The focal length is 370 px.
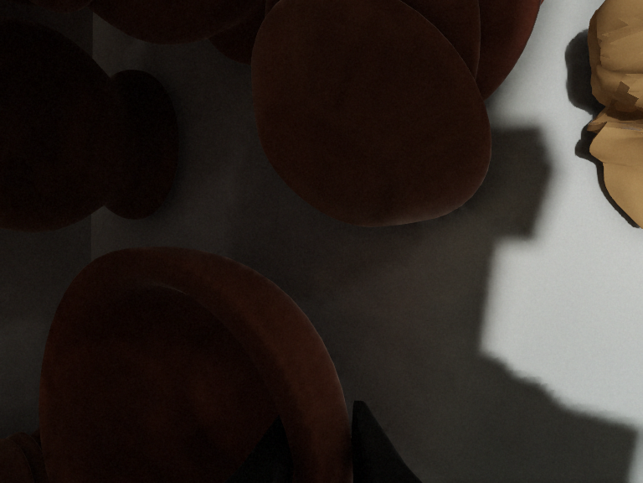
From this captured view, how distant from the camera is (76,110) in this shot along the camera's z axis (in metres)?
0.14

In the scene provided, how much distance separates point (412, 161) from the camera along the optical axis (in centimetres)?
7.6

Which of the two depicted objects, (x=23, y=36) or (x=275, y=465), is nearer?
(x=275, y=465)

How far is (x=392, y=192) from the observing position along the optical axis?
8.1 cm

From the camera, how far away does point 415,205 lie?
0.284 ft

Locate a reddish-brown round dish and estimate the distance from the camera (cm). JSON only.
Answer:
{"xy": [372, 142], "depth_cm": 7.3}

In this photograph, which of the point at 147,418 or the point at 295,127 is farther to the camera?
the point at 147,418

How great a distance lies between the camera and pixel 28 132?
0.418 ft

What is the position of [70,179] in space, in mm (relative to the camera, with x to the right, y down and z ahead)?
(-96, -24, 141)

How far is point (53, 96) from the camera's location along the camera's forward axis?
0.430 ft

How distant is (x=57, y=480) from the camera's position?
12.3 centimetres

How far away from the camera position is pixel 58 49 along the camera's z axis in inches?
5.41

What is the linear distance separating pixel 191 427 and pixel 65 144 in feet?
0.38

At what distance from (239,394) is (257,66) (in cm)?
10.8

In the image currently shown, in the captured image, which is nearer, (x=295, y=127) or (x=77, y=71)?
(x=295, y=127)

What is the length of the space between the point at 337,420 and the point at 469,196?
0.06 meters

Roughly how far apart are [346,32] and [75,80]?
0.395 ft

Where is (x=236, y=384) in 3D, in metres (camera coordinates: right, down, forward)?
(-0.031, 0.052, 0.134)
